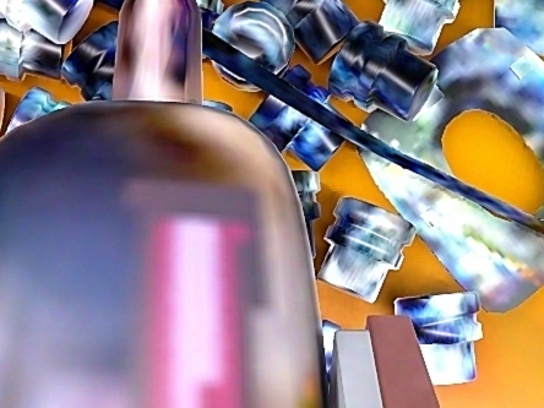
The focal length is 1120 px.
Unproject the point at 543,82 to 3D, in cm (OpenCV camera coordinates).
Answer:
(5.6, -2.5, 23.5)

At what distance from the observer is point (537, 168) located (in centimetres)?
23.8

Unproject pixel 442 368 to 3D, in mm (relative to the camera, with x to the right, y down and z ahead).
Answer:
(33, 32, 218)

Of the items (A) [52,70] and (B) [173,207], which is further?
(A) [52,70]

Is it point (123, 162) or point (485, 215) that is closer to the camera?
point (123, 162)

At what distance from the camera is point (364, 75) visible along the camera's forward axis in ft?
0.728

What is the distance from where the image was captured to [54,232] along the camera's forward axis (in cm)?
9.0

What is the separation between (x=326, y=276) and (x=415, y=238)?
2.5 centimetres

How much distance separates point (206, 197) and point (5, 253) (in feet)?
0.056

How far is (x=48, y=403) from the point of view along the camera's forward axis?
88 mm

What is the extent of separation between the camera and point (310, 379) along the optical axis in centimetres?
9.4

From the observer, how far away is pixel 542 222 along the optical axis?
21.8cm

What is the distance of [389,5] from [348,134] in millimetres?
31

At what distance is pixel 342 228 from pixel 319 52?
3.6 centimetres

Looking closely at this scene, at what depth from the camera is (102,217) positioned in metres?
0.091

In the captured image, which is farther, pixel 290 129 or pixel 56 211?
pixel 290 129

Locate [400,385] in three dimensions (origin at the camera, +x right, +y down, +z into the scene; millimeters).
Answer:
(10, 15, 92)

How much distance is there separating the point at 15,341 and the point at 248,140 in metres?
0.026

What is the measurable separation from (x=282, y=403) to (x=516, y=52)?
0.525ft

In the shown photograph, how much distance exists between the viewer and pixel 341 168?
0.236 m

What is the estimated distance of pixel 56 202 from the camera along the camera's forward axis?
0.091m
